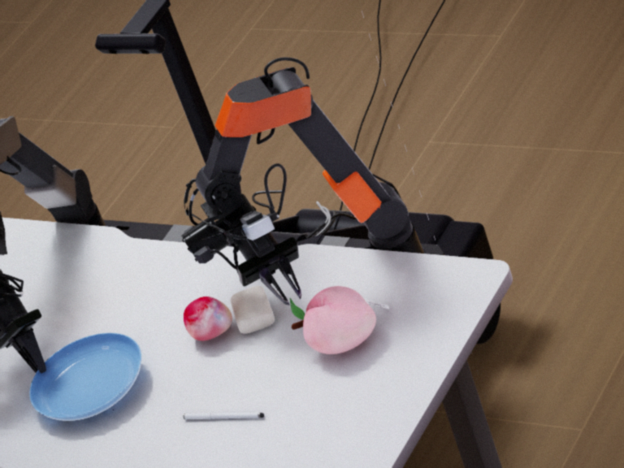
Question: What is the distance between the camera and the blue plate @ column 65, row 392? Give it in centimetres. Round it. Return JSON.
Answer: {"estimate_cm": 373}

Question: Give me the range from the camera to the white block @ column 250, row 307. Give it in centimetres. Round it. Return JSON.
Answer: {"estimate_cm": 373}

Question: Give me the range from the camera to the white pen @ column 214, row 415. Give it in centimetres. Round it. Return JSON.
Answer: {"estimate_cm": 357}

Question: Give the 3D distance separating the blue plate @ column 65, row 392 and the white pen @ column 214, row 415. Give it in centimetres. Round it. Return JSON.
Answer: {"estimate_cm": 30}

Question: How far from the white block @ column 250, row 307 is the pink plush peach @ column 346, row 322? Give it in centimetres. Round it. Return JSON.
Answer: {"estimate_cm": 23}

